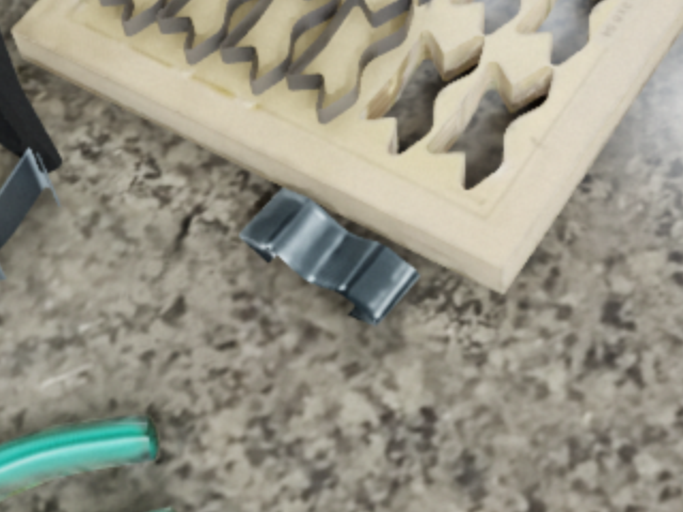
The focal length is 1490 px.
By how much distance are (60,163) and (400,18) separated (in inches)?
5.37

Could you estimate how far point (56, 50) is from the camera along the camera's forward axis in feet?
1.830

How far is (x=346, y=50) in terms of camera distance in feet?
1.796

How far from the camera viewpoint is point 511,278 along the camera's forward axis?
0.505 metres

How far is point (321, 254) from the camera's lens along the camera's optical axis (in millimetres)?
513

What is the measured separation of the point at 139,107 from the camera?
55.3 cm

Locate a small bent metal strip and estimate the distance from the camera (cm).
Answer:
(353, 274), 50.1 cm

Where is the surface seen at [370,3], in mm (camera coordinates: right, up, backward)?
(11, 95, -559)

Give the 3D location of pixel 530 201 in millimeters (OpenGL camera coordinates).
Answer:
(64, 18, -507)

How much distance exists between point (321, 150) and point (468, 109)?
5.7 centimetres

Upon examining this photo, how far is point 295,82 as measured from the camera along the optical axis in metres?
0.535

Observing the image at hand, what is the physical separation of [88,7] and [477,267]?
186 mm

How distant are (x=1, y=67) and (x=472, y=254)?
6.74 inches

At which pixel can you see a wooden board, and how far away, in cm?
(139, 28), 55.8 cm

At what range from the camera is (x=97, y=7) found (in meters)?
0.568

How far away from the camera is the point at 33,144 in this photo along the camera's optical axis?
52.0cm
